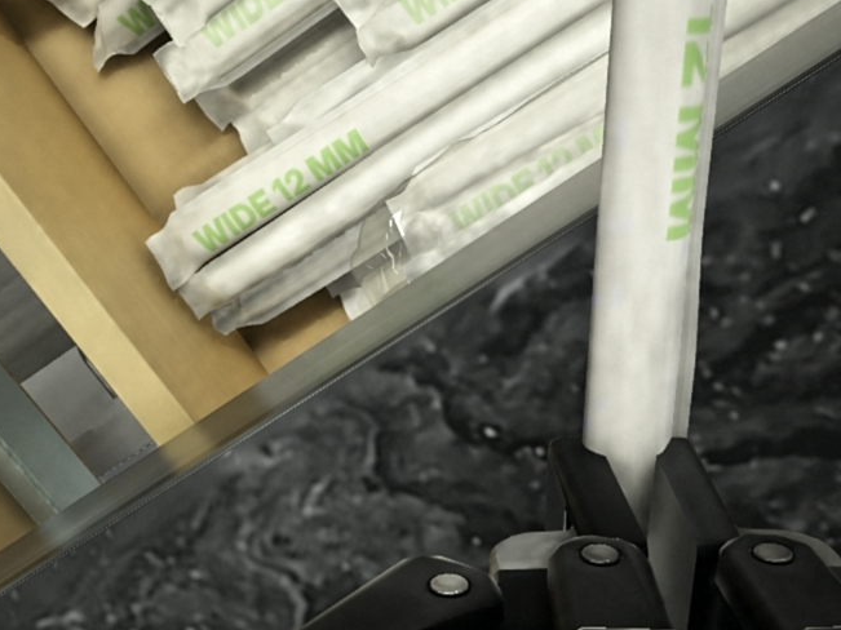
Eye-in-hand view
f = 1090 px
offset to the wrapped straw located at x=452, y=62, gripper frame: Left: 1 inch, up: 2 inches, forward: 6 inches
